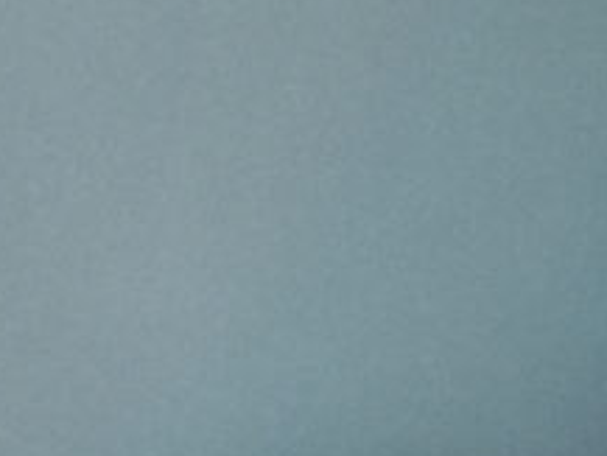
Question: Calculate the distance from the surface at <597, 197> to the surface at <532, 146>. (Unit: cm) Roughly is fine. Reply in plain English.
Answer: I get 3 cm.

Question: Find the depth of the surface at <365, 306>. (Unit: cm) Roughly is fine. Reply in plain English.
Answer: Estimated at 88 cm.

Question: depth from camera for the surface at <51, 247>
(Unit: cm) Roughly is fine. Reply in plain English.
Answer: 83 cm or so.

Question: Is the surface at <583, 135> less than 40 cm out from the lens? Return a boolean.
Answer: False

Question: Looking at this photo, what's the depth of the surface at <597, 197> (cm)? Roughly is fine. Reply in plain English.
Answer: About 90 cm.

